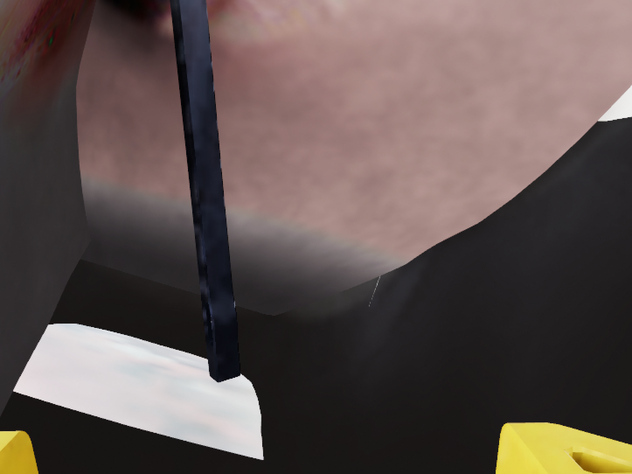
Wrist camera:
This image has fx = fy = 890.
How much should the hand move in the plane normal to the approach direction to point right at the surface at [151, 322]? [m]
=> 0.063 m left / 0.195 m down
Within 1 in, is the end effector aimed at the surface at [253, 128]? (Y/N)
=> N
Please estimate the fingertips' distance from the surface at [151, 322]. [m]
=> 0.360 m
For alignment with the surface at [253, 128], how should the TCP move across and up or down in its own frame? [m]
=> 0.009 m left / 0.081 m down
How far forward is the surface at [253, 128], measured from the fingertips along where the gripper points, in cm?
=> 28.0 cm
